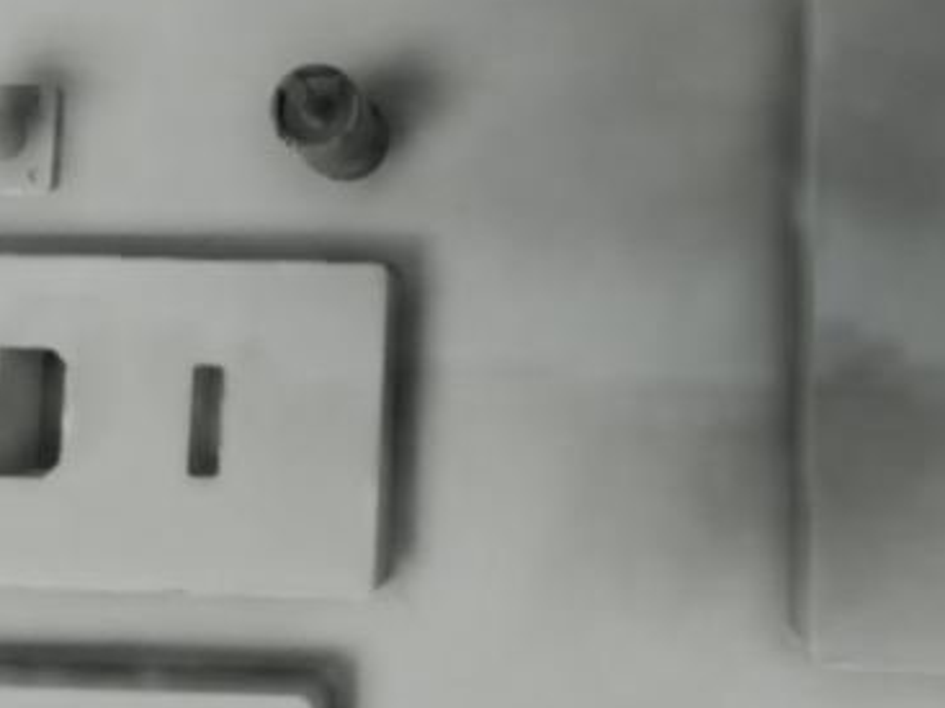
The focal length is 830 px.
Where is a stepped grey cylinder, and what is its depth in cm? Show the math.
Position in the image: (318, 106)
Endpoints: (284, 77), (375, 168)
Apparent size = √((375 - 284)² + (168 - 77)²) = 129 px
Physical size ≈ 1.9 cm
Depth = focal length × physical size / apparent size = 830 × 1.9 / 129 = 12.2 cm
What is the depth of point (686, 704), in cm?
13.1
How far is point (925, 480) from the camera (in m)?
0.119
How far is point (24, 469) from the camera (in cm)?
13.5
